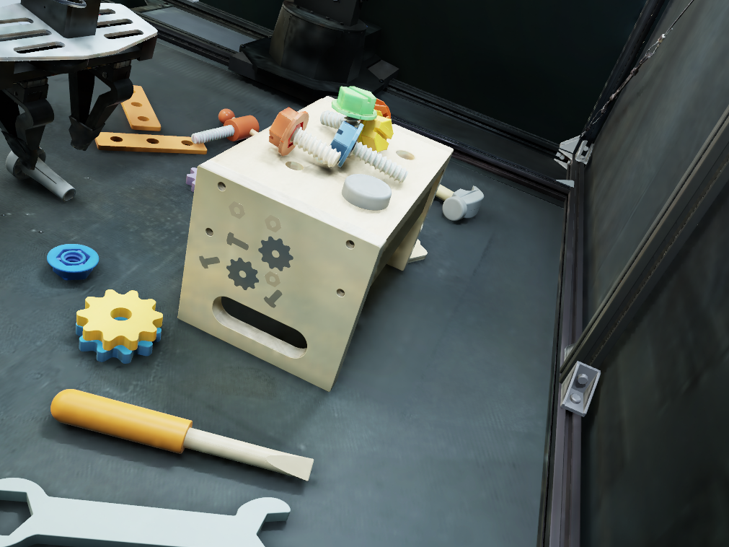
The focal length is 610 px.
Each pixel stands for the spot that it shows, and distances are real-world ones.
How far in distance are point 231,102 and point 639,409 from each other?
630 millimetres

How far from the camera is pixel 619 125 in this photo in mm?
842

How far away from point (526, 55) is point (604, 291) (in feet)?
1.716

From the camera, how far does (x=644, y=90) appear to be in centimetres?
77.4

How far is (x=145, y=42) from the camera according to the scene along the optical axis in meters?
0.504

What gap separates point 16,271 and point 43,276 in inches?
0.71

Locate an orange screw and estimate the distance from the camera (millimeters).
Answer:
(285, 139), 405 millimeters

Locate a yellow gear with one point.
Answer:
(140, 322)

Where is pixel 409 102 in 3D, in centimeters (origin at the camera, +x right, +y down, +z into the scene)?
(7.5, -28.6, 102.2)

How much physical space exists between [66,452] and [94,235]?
215 mm

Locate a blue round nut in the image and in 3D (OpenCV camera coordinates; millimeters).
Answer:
(73,257), at (-219, -11, 461)

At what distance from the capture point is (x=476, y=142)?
0.955 meters

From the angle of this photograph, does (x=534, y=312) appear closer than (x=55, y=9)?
No

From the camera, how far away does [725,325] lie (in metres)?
0.316

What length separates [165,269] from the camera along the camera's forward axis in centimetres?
49.3

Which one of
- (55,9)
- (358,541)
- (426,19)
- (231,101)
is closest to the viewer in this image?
(358,541)

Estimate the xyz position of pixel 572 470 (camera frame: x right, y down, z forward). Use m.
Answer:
(0.142, 0.135, 0.410)

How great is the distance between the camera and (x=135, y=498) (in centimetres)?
33.0

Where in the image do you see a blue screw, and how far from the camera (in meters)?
(350, 144), 0.413 meters

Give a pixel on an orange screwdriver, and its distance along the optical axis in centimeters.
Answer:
(146,421), 34.8 centimeters

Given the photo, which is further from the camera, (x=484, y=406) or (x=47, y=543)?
(x=484, y=406)

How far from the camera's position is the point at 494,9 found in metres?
0.934

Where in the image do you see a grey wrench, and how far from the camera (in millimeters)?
[146,535], 305 millimeters
